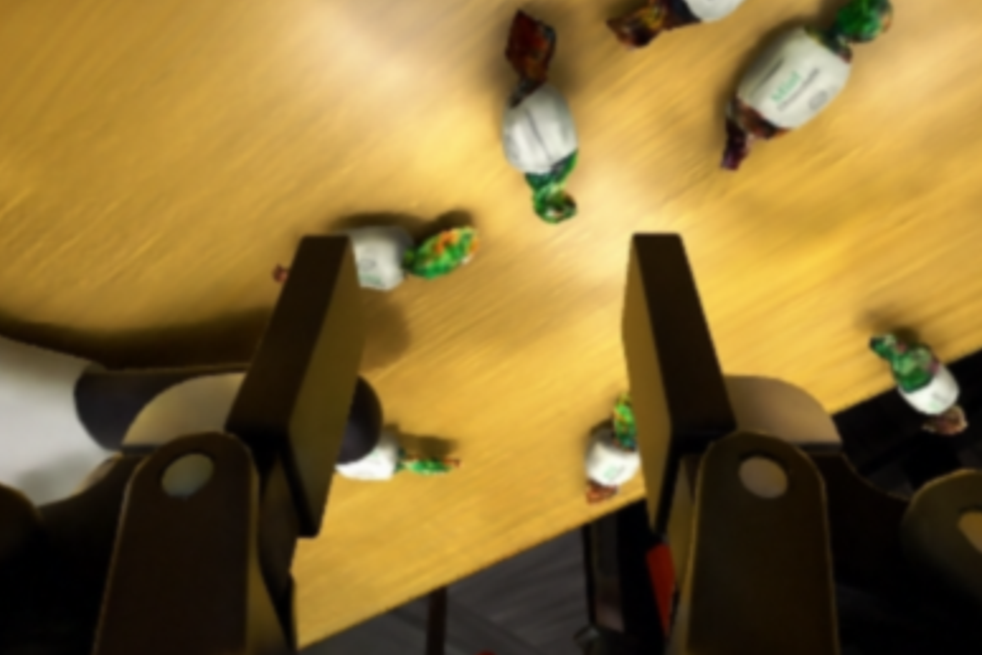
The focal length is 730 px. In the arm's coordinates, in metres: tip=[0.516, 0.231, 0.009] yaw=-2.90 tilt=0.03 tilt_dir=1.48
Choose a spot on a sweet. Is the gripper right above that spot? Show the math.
Sweet: at (529, 151)
Where the gripper would land: (507, 50)
Gap right in the picture ≈ 0.006 m
Gap up in the picture ≈ -0.022 m
Picture right, in the arm's axes = (cos(yaw), sin(yaw)) = (cos(-2.90), sin(-2.90)) = (-0.971, -0.239)
Picture up, in the arm's axes = (-sin(yaw), cos(yaw)) = (0.239, -0.971)
Move = gap right * picture right + gap up * picture up = 0.006 * (-0.971, -0.239) + (-0.022) * (0.239, -0.971) = (-0.011, 0.020) m
New position = tip + move = (0.516, 0.231) + (-0.011, 0.020) = (0.505, 0.251) m
Distance to move = sqrt((-0.011)^2 + 0.020^2) = 0.023 m
Lined up (within 0.02 m)? 0.023 >= 0.02, so no
